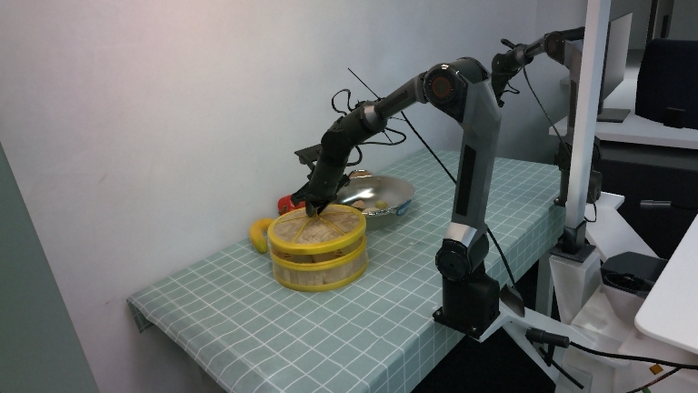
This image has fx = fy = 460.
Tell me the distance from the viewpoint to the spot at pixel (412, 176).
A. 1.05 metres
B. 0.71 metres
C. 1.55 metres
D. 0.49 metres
C

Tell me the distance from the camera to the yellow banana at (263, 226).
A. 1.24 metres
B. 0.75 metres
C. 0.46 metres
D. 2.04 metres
A

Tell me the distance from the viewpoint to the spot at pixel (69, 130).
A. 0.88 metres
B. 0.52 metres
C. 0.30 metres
A

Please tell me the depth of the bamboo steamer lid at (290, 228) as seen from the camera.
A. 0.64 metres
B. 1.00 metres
B

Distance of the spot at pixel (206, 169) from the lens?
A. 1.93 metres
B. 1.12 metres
B

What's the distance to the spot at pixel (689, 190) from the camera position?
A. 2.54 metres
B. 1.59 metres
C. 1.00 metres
B

